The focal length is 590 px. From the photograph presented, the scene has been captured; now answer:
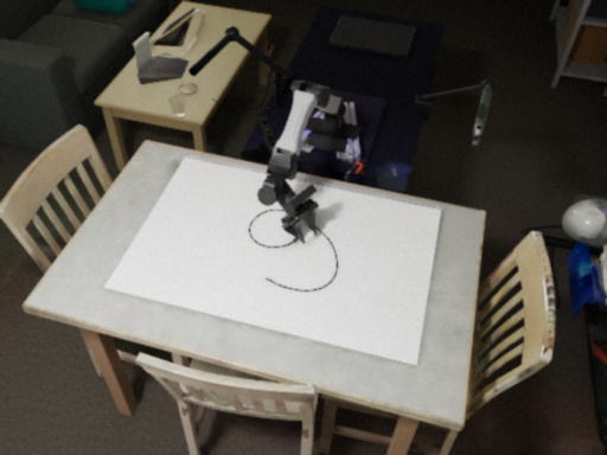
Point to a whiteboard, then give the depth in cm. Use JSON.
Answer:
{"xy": [195, 235], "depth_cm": 181.7}

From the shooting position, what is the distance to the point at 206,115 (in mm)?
2749

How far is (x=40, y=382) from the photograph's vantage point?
229.7 centimetres

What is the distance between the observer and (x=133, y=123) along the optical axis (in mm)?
3401

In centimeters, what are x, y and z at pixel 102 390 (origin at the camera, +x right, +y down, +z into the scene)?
(-77.4, 62.8, 228.0)

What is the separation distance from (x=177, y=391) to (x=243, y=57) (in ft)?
6.524

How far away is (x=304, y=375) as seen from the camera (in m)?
1.511

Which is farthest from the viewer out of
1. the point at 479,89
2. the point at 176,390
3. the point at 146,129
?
the point at 146,129

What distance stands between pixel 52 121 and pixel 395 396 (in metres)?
2.291

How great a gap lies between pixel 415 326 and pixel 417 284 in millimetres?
144

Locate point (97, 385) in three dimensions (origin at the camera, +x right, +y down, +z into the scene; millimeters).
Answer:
(-796, 613, 2293)

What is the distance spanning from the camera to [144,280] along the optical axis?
1694 mm

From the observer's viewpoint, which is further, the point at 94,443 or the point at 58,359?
the point at 58,359

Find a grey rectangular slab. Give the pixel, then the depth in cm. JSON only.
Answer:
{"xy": [353, 33], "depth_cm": 268.0}

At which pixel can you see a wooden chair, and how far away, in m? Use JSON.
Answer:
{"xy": [18, 199], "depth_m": 1.745}

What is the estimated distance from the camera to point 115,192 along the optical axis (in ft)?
6.367

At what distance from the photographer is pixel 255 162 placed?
210.7 cm

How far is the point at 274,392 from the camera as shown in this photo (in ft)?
4.443

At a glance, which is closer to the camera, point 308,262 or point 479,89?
point 308,262

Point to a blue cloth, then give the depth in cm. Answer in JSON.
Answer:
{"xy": [589, 290], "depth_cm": 213.3}

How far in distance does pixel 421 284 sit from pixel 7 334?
68.50 inches
